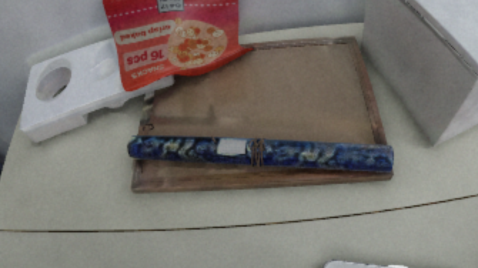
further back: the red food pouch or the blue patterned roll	The red food pouch.
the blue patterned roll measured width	38 millimetres.
